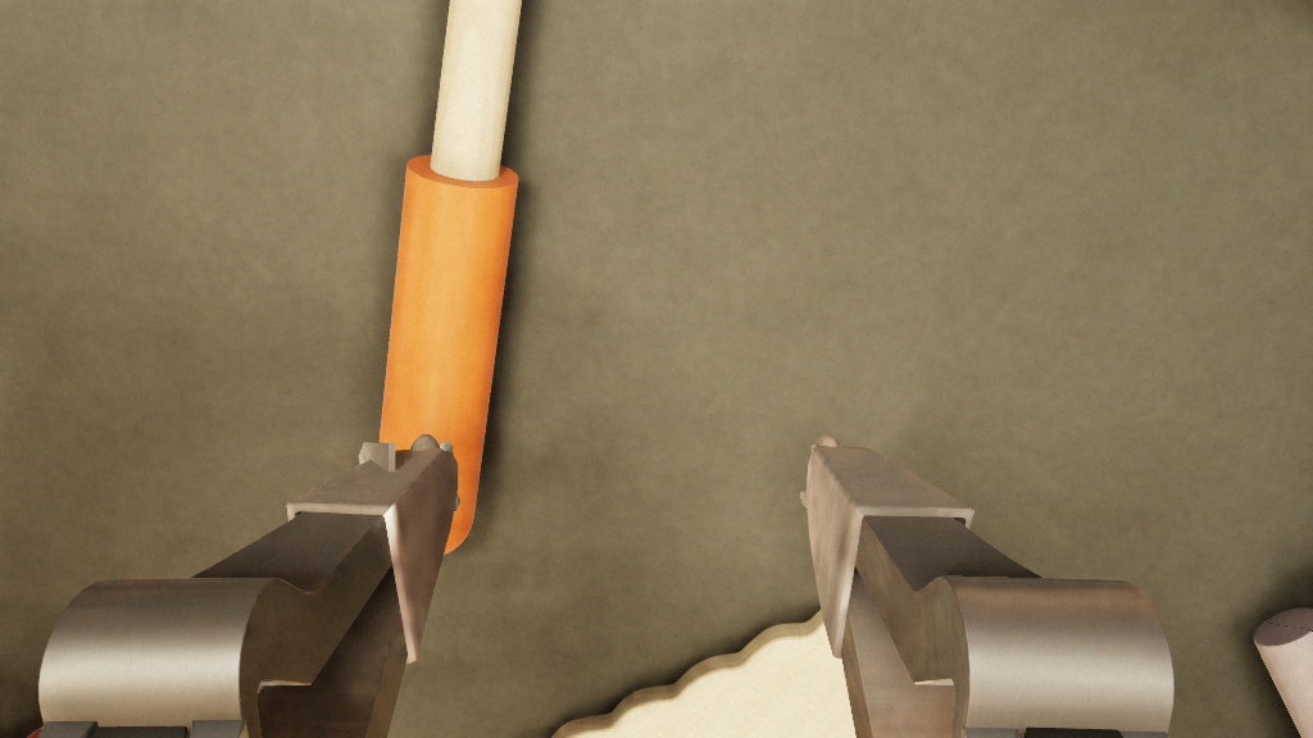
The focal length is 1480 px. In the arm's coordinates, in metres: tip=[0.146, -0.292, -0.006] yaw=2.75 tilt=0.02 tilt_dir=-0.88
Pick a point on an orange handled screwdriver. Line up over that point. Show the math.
Orange handled screwdriver: pixel (468, 286)
Spot straight below the gripper: (641, 307)
Error right in the picture: about -0.030 m
Error up in the picture: about 0.010 m
Picture right, in the arm's axes = (cos(yaw), sin(yaw)) = (cos(2.75), sin(2.75)) = (-0.924, 0.382)
Picture up, in the arm's axes = (-sin(yaw), cos(yaw)) = (-0.382, -0.924)
Move = error right * picture right + error up * picture up = -0.030 * (-0.924, 0.382) + 0.010 * (-0.382, -0.924) = (0.024, -0.021) m
New position = tip + move = (0.146, -0.292) + (0.024, -0.021) = (0.170, -0.313) m
Distance to move = sqrt(0.024^2 + (-0.021)^2) = 0.032 m
Lined up before moving (within 0.02 m)? 0.032 >= 0.02, so no
